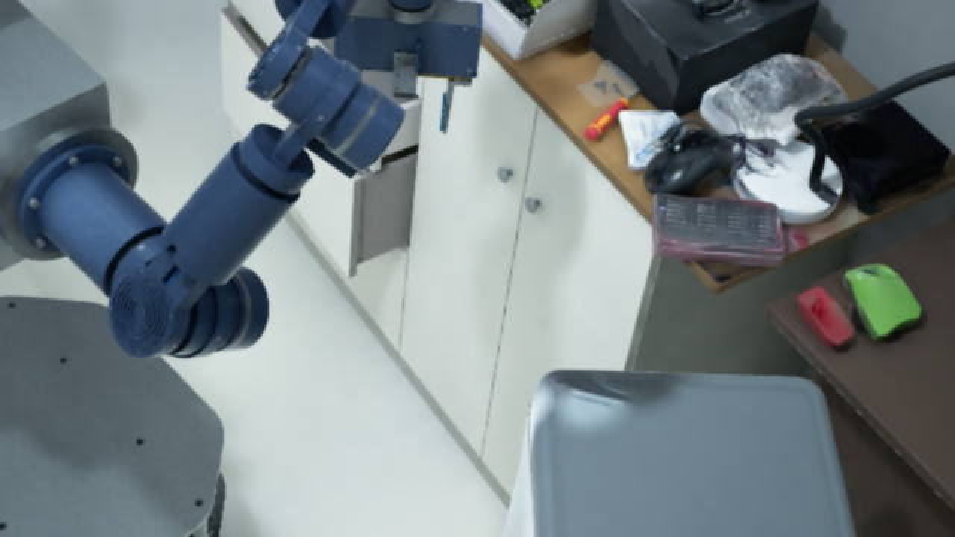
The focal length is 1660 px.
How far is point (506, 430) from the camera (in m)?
2.731
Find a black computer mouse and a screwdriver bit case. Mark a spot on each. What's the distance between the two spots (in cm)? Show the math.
Black computer mouse: at (693, 152), depth ≈ 207.6 cm
Screwdriver bit case: at (718, 217), depth ≈ 204.0 cm
Difference in the image plane ≈ 8.5 cm
Depth difference = 207.6 - 204.0 = 3.6 cm
Distance = √(difference in the image plane² + depth difference²) = √(8.5² + 3.6²) = 9.2 cm
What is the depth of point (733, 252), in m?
2.021
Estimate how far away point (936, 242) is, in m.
2.180
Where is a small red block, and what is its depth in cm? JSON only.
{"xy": [815, 315], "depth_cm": 203.6}
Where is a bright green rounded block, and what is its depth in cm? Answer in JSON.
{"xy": [894, 305], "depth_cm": 205.7}
